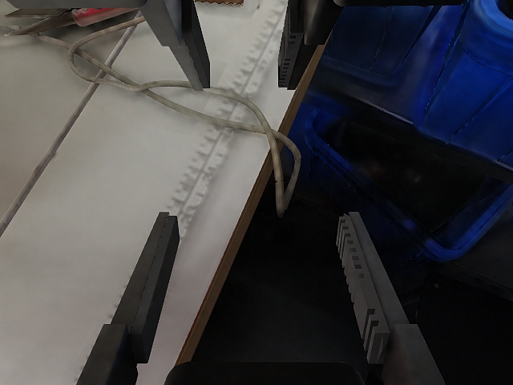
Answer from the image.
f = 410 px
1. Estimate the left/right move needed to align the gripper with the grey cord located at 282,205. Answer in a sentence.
My estimate is 1.3 centimeters right.
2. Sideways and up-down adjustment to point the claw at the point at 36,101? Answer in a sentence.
Correction is 12.9 centimeters left and 1.2 centimeters up.
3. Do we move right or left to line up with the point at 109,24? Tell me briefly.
From what I can see, left.
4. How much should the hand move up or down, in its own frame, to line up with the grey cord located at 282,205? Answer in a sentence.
The gripper should go 3.2 centimeters down.
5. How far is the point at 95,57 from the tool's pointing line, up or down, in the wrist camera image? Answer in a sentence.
Move 3.1 centimeters up.
